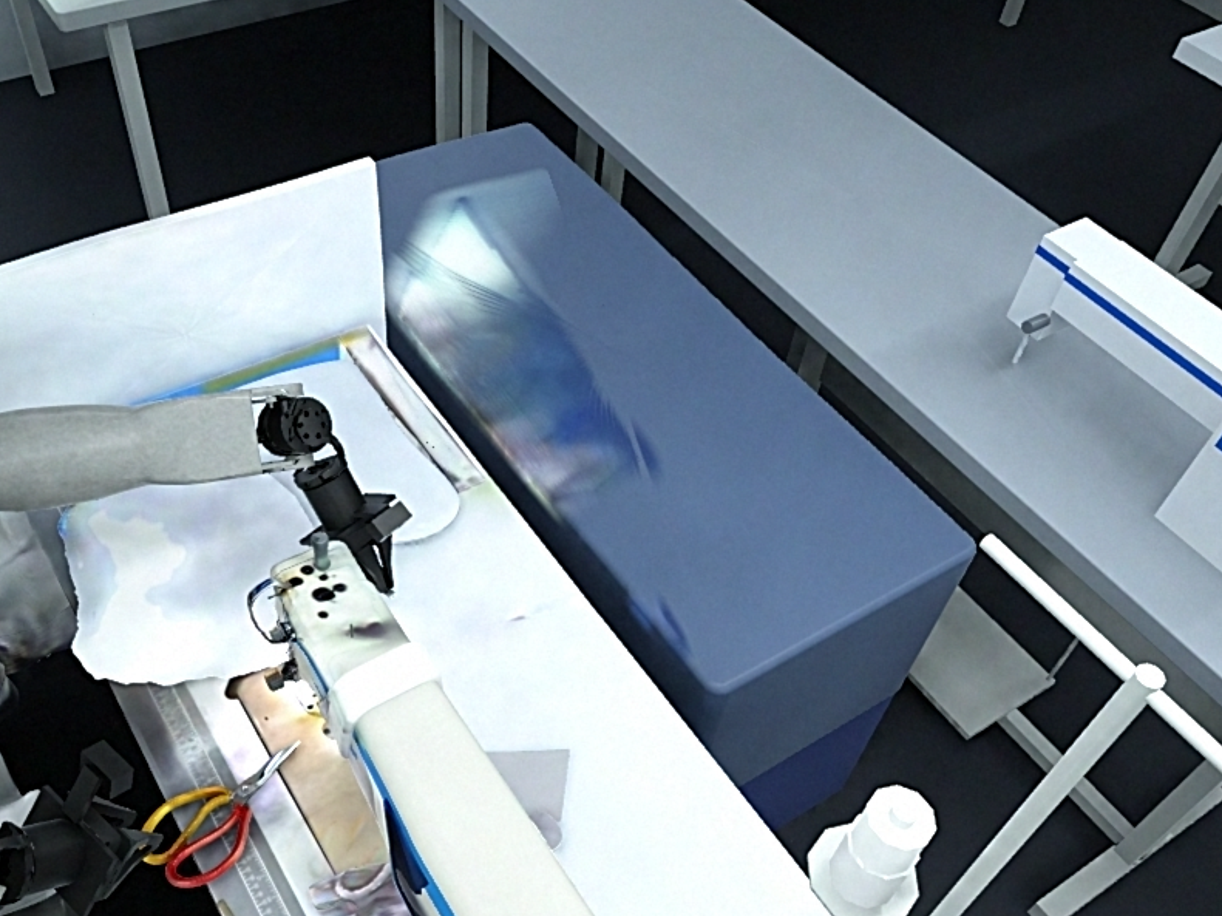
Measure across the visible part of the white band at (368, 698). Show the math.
True size ≈ 11.5 cm
Edge pixels: (330, 727), (428, 655)
Size in pixels = √((428 - 330)² + (727 - 655)²) = 122 px
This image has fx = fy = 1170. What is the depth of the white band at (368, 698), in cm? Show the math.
Depth = focal length · true size / size in pixels = 1170 · 11.5 / 122 = 110.3 cm
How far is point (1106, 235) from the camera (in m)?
1.591
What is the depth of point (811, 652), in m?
1.467
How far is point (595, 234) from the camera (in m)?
1.928
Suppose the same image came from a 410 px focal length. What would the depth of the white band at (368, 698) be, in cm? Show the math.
Depth = focal length · true size / size in pixels = 410 · 11.5 / 122 = 38.6 cm
